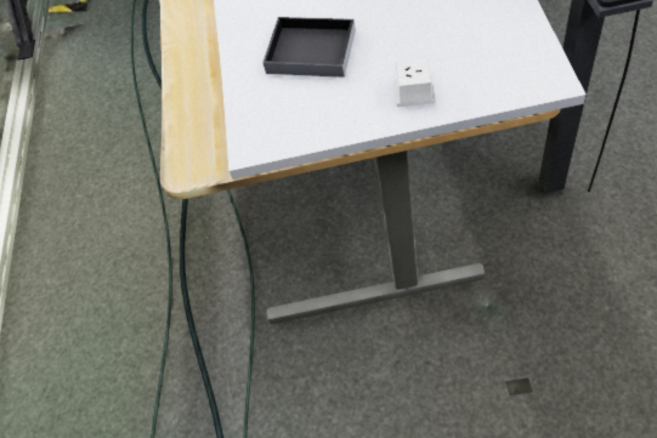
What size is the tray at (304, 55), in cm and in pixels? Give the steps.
Actual size ~ 12.4 cm
Opposite edges: (268, 44), (350, 48)
Apparent size = sqrt((350 - 268)**2 + (48 - 44)**2) = 82 px
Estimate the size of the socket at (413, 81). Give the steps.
Actual size ~ 6.1 cm
Opposite edges: (411, 60), (416, 105)
Apparent size = sqrt((416 - 411)**2 + (105 - 60)**2) = 45 px
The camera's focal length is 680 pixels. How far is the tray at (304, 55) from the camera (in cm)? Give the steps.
Depth = focal length * actual size / apparent size = 680 * 12.4 / 82 = 102.8 cm
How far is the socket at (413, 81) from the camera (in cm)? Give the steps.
Depth = focal length * actual size / apparent size = 680 * 6.1 / 45 = 92.2 cm
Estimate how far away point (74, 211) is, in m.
1.657
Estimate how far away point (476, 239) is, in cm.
147.9
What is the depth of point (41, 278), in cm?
155.3
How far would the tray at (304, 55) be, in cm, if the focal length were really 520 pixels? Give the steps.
Depth = focal length * actual size / apparent size = 520 * 12.4 / 82 = 78.6 cm
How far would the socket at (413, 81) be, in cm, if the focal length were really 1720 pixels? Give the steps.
Depth = focal length * actual size / apparent size = 1720 * 6.1 / 45 = 233.2 cm
